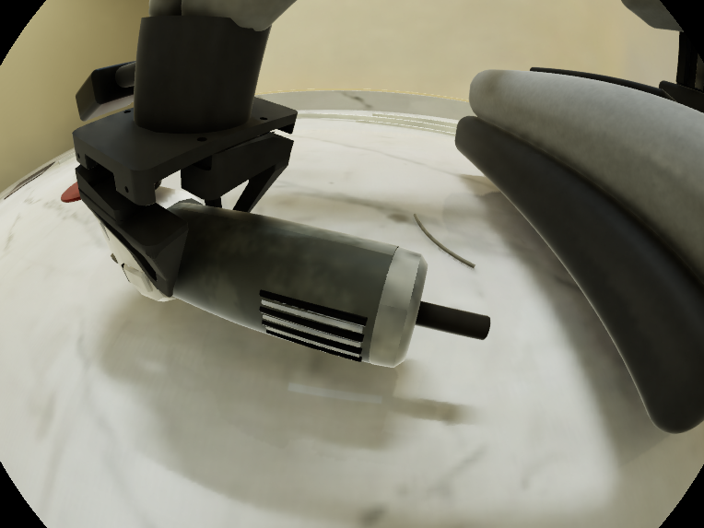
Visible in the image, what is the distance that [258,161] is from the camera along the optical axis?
12.6 cm

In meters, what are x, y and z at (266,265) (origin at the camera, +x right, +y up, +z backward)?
(-0.036, -0.001, -0.114)

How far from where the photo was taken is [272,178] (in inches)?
6.01

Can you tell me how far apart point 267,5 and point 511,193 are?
0.263 metres

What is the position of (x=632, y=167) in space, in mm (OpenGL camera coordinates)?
(164, 56, -96)

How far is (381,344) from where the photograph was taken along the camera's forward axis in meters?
0.105

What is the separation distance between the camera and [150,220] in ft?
0.287

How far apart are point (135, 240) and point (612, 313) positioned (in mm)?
237

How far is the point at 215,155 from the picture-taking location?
0.298 ft

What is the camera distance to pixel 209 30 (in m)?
0.060

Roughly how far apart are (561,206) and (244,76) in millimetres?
216

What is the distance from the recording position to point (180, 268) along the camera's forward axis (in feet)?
0.414

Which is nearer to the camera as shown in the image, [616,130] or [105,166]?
[105,166]

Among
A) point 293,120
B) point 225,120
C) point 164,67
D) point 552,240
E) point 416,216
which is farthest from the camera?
point 416,216

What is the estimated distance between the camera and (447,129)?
0.782m

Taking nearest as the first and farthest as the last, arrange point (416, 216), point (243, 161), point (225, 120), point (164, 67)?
1. point (164, 67)
2. point (225, 120)
3. point (243, 161)
4. point (416, 216)

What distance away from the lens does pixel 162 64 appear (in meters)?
0.062

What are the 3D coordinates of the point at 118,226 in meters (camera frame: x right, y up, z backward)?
(-0.089, 0.014, -0.080)

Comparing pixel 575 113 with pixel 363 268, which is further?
pixel 575 113

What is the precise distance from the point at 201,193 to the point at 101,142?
0.049 meters

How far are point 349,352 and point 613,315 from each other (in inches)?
6.09

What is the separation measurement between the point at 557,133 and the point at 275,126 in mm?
214
